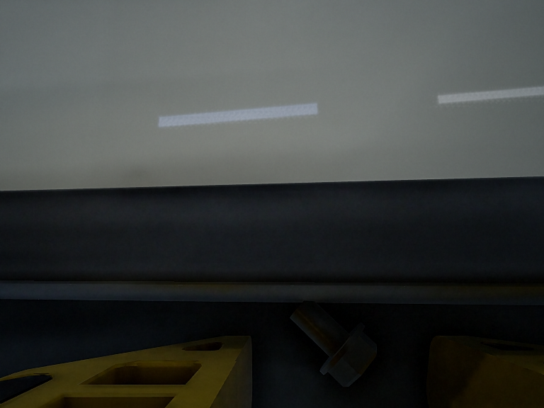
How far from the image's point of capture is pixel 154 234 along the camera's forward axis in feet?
0.166

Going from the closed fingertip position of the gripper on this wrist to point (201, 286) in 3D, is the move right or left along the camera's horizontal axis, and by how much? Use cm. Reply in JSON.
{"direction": "left", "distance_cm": 2.3}

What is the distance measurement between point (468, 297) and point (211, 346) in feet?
0.141

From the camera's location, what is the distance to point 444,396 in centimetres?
6.5

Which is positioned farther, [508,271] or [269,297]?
[269,297]

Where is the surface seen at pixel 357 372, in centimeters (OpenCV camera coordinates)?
(1.6, 3.1, 6.8)

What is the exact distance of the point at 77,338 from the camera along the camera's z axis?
0.288ft

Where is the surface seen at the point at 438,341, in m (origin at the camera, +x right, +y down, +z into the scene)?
(0.030, 0.025, 0.067)

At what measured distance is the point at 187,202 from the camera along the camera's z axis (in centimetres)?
5.1

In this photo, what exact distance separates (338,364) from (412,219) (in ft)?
0.121

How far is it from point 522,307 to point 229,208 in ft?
0.223

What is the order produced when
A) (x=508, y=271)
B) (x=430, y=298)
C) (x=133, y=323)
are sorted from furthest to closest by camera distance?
(x=133, y=323), (x=430, y=298), (x=508, y=271)

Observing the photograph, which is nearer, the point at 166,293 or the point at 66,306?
the point at 166,293

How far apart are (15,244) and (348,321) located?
0.063m

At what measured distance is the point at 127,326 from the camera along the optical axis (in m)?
0.087

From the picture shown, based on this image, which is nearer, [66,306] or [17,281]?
[17,281]

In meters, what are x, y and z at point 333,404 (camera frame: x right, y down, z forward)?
(0.013, 0.041, 0.077)

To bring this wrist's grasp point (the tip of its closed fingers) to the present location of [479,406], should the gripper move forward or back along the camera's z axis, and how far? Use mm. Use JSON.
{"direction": "back", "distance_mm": 16}

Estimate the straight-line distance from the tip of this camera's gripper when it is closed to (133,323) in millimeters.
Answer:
48

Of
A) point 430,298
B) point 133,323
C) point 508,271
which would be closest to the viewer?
point 508,271

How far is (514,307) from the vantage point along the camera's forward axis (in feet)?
0.258

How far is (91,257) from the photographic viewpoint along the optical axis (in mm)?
51

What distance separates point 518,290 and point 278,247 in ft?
0.106

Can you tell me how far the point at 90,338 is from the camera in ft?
0.286

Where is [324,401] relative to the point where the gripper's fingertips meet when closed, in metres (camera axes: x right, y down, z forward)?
(-0.002, 0.010, 0.006)

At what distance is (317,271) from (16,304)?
84mm

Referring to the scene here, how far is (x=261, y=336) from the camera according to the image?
0.083 metres
